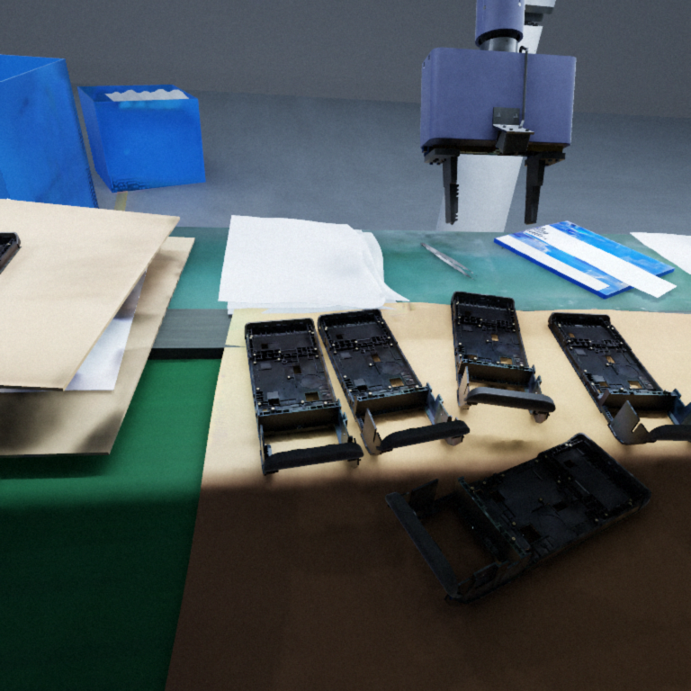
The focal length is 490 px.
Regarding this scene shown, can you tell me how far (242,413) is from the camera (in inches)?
18.25

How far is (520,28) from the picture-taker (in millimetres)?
482

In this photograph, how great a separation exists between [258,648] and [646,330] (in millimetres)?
565

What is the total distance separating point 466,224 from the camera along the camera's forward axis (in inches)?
47.41

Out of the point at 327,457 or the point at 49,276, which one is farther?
the point at 49,276

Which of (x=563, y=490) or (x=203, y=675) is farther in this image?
(x=563, y=490)

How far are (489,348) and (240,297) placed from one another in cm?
28.6

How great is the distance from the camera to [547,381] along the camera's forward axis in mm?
524

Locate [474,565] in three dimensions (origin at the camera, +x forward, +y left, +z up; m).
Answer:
(0.360, -0.094, -0.160)

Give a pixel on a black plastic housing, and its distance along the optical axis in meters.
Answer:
(546, 480), 0.418 meters

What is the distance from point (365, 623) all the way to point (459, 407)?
0.220m

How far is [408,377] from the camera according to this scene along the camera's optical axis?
1.661ft

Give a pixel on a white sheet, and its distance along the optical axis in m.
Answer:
(299, 258), 0.667 m

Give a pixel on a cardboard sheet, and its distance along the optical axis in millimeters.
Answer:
(82, 411), 437 millimeters

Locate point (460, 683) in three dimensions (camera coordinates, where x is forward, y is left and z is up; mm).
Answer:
(299, -69, -204)

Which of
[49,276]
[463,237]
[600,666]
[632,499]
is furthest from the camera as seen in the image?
[463,237]

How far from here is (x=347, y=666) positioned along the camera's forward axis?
0.302m

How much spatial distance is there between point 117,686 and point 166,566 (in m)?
0.074

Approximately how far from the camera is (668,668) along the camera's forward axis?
0.314 metres

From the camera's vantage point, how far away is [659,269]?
0.763 m
